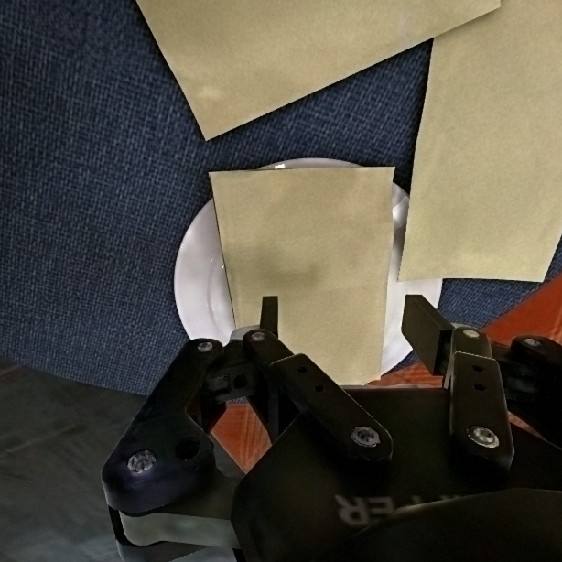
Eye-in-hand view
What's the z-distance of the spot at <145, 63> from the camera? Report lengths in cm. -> 18.5 cm.
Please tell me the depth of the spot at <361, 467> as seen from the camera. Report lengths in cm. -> 7.1 cm.
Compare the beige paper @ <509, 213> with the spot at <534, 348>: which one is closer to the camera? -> The spot at <534, 348>.
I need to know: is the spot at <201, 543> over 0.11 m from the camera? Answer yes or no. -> No.
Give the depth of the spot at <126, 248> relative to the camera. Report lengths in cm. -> 23.0 cm.
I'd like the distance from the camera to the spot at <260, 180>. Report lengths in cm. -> 19.2 cm.
